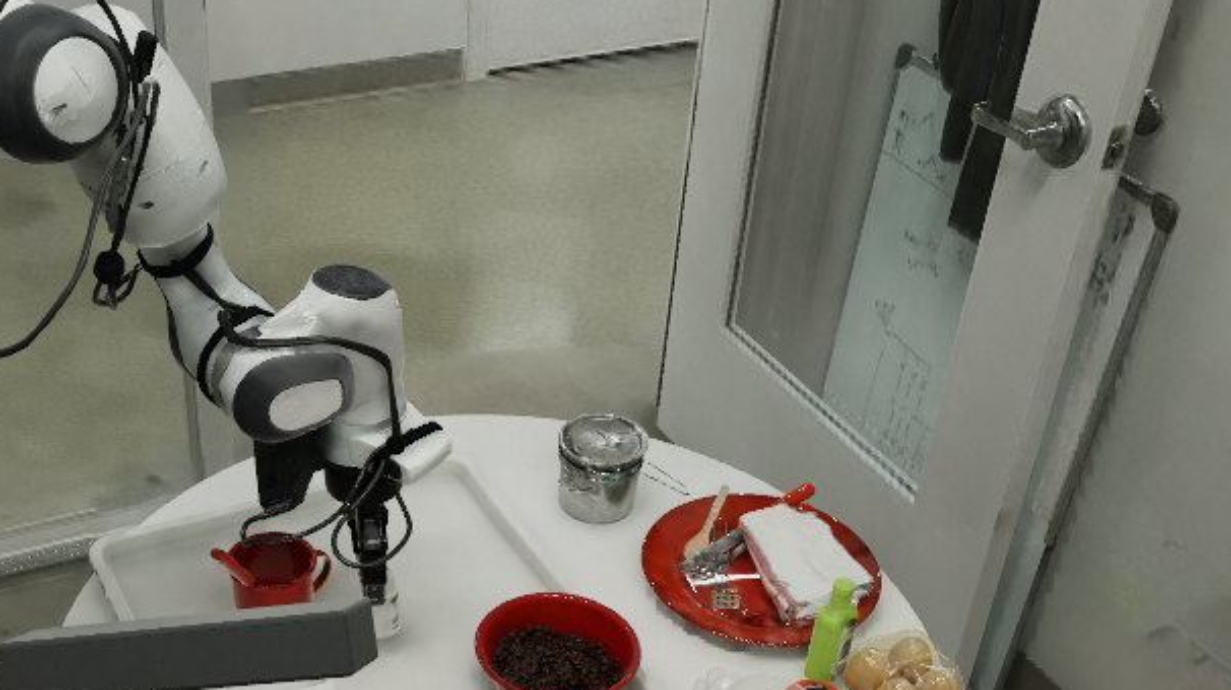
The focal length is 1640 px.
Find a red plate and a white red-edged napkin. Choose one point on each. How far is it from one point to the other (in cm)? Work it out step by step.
Red plate: at (675, 585), depth ≈ 174.5 cm
White red-edged napkin: at (795, 538), depth ≈ 177.8 cm
Difference in the image plane ≈ 14.3 cm
Depth difference = 177.8 − 174.5 = 3.3 cm
Distance = √(difference in the image plane² + depth difference²) = √(14.3² + 3.3²) = 14.7 cm
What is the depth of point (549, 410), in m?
3.358
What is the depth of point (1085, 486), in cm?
243.6
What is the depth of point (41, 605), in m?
2.825
